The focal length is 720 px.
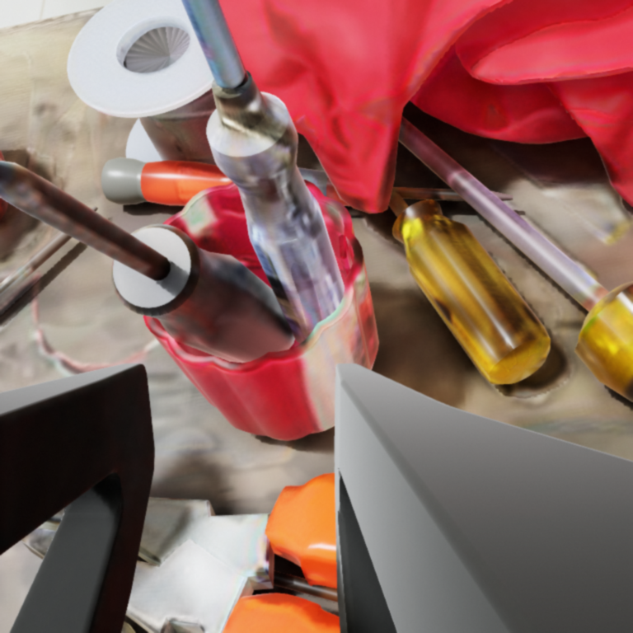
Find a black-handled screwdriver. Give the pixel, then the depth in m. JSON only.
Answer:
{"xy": [220, 307], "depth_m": 0.138}

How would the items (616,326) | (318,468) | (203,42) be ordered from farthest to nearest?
(318,468) → (616,326) → (203,42)

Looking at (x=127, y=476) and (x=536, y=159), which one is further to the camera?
(x=536, y=159)

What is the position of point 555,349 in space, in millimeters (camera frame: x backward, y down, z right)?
(-189, 9, 63)

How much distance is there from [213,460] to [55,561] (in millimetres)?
121

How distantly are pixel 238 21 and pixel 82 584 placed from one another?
15.9 centimetres

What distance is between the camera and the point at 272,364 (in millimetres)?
148

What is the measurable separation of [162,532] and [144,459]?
9.1 centimetres

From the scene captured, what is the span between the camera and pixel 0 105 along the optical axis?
27.3cm

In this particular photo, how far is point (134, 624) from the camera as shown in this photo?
0.578 ft

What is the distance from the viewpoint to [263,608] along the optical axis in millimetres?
152

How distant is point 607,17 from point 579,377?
0.294 feet

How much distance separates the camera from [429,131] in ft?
0.754

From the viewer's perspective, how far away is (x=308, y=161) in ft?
0.765

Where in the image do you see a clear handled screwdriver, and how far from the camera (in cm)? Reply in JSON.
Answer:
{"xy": [281, 218], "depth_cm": 13.9}

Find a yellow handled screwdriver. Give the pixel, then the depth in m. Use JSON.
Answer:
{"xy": [496, 307], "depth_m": 0.175}

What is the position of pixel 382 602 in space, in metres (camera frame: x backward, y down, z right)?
(-0.069, 0.027, 0.006)

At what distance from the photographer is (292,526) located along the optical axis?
162 mm

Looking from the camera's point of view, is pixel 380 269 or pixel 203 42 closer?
pixel 203 42

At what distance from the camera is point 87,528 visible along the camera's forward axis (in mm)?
74
